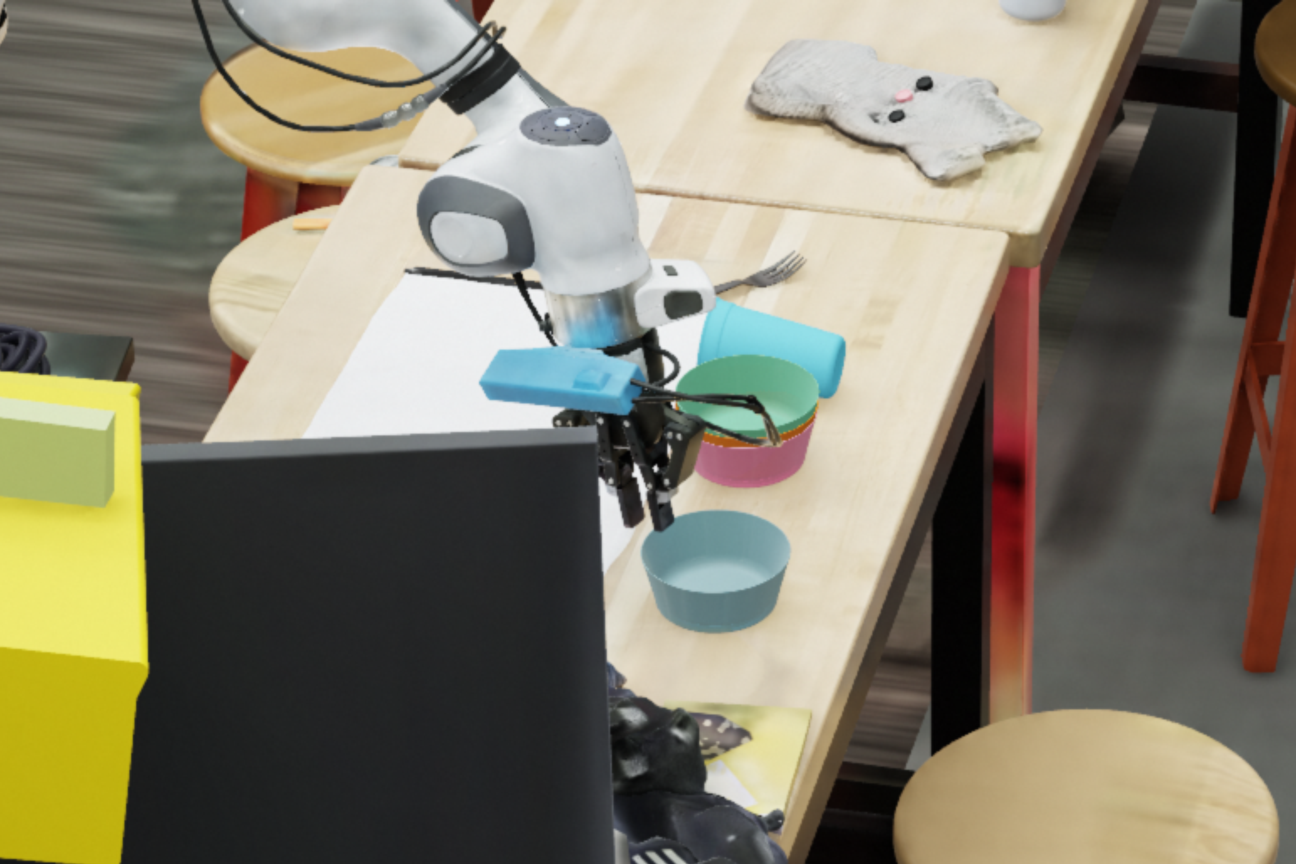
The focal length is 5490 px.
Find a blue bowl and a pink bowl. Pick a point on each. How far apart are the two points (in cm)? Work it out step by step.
Blue bowl: at (703, 550), depth ≈ 445.7 cm
Pink bowl: at (720, 464), depth ≈ 454.7 cm
Offset across the image ≈ 7.2 cm
Depth offset = 454.7 - 445.7 = 9.0 cm
Straight-line distance = √(offset across the image² + depth offset²) = √(7.2² + 9.0²) = 11.5 cm
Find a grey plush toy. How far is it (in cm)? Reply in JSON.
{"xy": [827, 89], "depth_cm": 508.8}
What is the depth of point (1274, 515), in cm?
599.7
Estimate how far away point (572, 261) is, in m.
4.273
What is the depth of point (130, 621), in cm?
256.4
